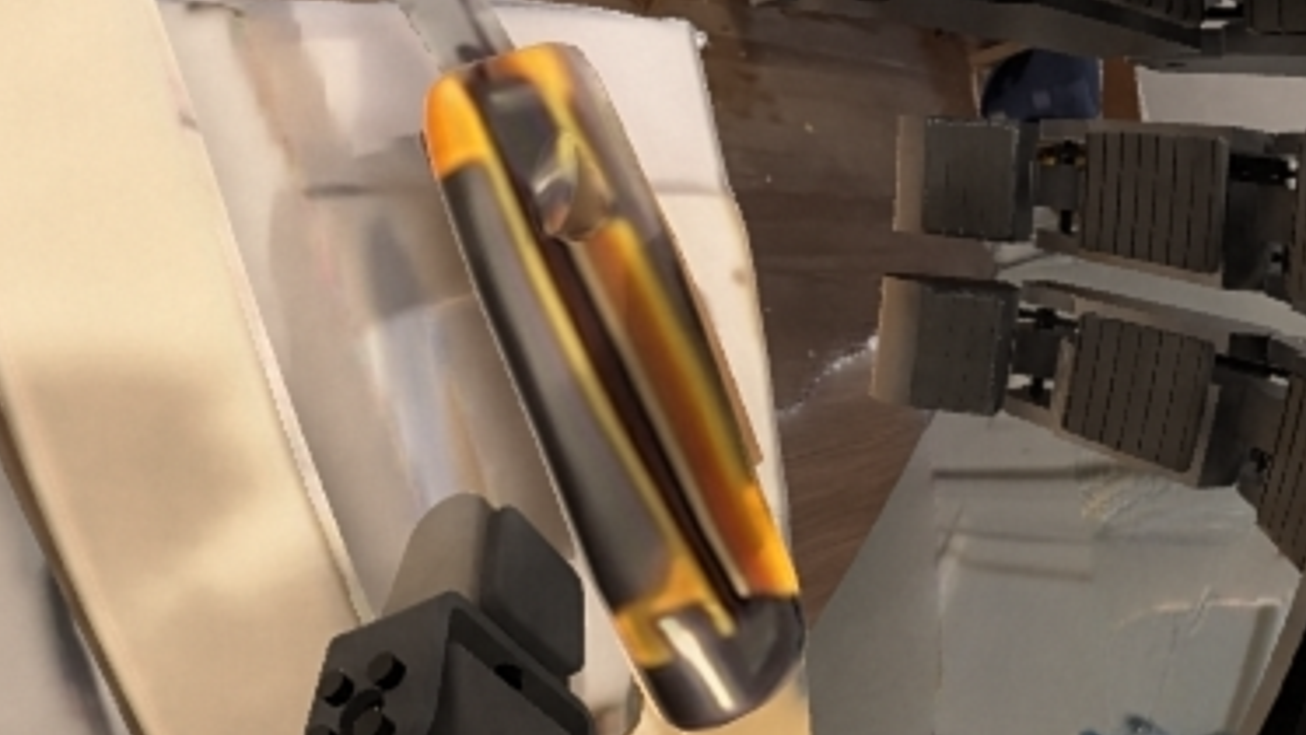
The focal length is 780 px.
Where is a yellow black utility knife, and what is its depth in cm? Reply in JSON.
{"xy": [642, 460], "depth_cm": 15.0}
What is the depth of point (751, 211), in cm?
144.8
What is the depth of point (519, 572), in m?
0.090
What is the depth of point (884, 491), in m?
1.463
